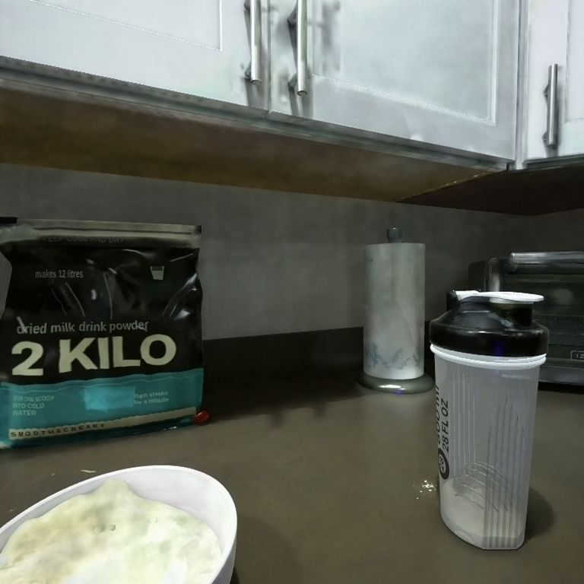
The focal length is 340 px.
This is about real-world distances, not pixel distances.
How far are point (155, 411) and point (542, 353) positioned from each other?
0.49 metres

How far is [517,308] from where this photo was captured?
0.28 m

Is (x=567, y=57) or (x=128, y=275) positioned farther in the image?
(x=567, y=57)

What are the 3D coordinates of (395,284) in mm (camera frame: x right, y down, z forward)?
(210, -15, 683)

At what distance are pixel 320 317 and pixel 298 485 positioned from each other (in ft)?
1.56

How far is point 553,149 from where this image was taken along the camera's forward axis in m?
0.58

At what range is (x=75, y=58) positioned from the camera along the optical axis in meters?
0.33

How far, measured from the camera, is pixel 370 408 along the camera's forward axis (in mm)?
604

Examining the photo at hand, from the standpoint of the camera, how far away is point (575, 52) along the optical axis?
570 mm

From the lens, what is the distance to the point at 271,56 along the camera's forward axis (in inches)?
16.08

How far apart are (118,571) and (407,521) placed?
0.25m

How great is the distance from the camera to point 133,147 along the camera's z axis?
501 millimetres

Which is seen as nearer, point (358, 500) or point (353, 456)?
point (358, 500)

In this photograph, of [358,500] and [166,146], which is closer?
[358,500]

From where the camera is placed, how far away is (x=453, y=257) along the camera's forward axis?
100.5 cm

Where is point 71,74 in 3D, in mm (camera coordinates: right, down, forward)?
(-219, -215, 334)

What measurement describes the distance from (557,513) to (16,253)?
737mm
